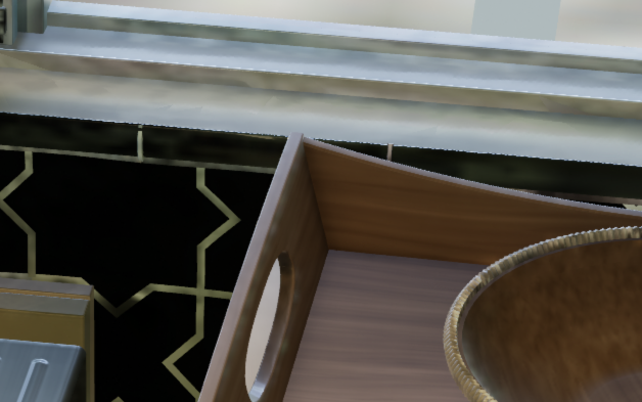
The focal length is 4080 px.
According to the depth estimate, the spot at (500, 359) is two hundred twenty-five centimetres from the camera.
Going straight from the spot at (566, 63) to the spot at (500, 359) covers thirty-eight centimetres.
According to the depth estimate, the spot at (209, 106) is two hundred fifty-four centimetres from the camera.
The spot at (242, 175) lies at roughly two hundred fifty-two centimetres from the camera.
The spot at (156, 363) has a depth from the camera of two hundred fifty-nine centimetres.
